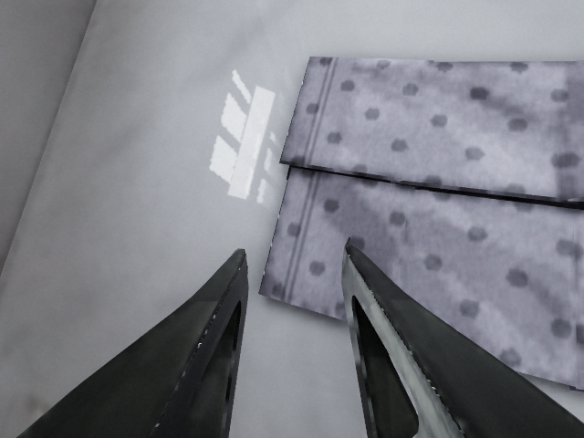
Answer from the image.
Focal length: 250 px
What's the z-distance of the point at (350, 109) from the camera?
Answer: Around 150 mm
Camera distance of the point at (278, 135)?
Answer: Around 170 mm
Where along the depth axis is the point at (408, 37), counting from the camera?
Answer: Around 162 mm
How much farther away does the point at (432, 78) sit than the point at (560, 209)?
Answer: Around 25 mm
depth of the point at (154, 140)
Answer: Around 194 mm
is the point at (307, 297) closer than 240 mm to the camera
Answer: Yes
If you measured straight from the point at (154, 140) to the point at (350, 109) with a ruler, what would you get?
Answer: Around 147 mm
